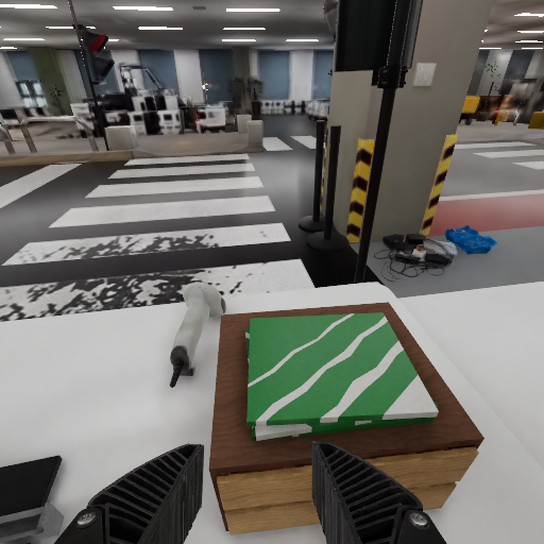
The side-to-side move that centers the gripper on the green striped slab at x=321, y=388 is 4.8 cm right.
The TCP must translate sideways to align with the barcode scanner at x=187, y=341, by 11.6 cm left.
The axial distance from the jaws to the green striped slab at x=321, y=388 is 11.1 cm.
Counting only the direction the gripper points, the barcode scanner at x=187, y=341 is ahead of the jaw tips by 28.5 cm.
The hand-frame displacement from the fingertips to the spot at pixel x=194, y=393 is 10.1 cm left, 6.1 cm down and 27.6 cm forward.
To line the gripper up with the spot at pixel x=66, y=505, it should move 20.6 cm left and 13.8 cm down.
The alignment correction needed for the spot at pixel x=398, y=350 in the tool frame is 12.9 cm right and 2.6 cm up.
